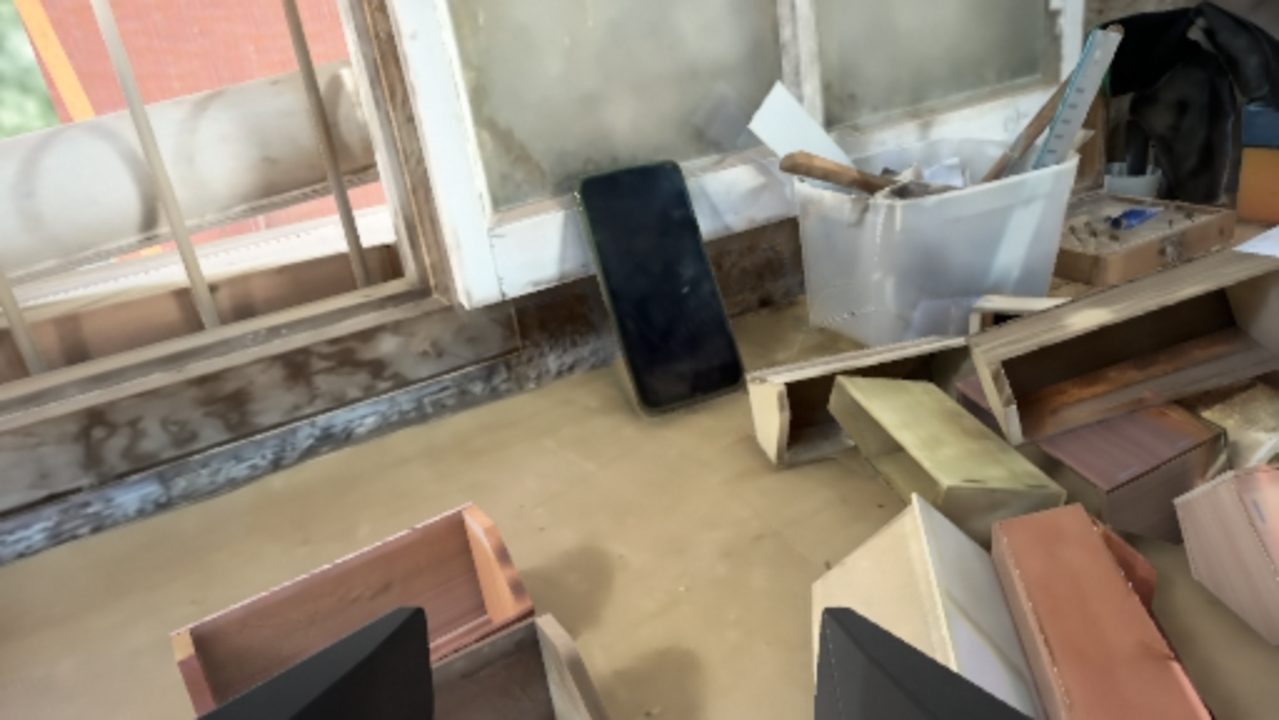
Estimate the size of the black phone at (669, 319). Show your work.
True span ≈ 16.6 cm
Edges: (621, 167), (697, 404)
Span in pixels = √((697 − 621)² + (404 − 167)²) = 249 px
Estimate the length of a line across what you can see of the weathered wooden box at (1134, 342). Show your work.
True span ≈ 6.2 cm
Edges: (1116, 283), (1154, 406)
Span in pixels = √((1154 − 1116)² + (406 − 283)²) = 129 px
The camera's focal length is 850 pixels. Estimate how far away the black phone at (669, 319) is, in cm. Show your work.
Depth = focal length × true span / span in pixels = 850 × 16.6 / 249 = 56.7 cm
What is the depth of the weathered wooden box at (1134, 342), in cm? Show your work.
Depth = focal length × true span / span in pixels = 850 × 6.2 / 129 = 40.9 cm
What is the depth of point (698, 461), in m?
0.504
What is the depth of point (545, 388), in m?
0.616
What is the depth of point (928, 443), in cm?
38.6
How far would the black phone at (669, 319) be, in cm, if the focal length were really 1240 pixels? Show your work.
Depth = focal length × true span / span in pixels = 1240 × 16.6 / 249 = 82.7 cm
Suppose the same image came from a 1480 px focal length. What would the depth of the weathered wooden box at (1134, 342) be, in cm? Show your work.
Depth = focal length × true span / span in pixels = 1480 × 6.2 / 129 = 71.1 cm
